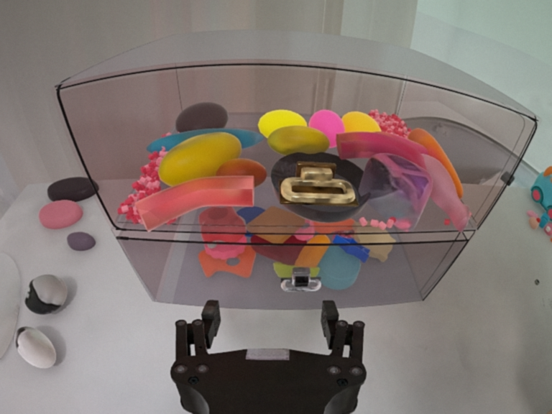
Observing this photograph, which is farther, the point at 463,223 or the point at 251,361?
the point at 463,223

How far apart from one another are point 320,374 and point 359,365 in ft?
0.063

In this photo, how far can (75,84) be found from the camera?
104 millimetres

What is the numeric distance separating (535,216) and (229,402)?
0.707 metres

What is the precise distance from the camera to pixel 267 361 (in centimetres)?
11.0

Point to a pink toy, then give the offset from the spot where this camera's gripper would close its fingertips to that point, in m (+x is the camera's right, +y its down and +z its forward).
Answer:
(67, 215), offset (-0.347, -0.058, 0.181)

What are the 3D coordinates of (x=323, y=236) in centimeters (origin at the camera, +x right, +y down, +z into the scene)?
(5.6, 3.5, 31.2)

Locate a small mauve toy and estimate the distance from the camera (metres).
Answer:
(81, 244), 0.316 metres

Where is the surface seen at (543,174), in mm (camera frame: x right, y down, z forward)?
(682, -83, 427)

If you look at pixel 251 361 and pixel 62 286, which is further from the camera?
pixel 62 286

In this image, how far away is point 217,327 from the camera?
6.31 inches

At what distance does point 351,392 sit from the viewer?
0.094 m

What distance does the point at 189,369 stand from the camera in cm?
10.1

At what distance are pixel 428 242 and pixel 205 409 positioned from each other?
21.0 centimetres

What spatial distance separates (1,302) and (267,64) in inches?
18.68

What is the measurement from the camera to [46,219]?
340 millimetres

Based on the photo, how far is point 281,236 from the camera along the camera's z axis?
1.009ft

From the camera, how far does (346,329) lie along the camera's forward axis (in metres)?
0.141

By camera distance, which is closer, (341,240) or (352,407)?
(352,407)
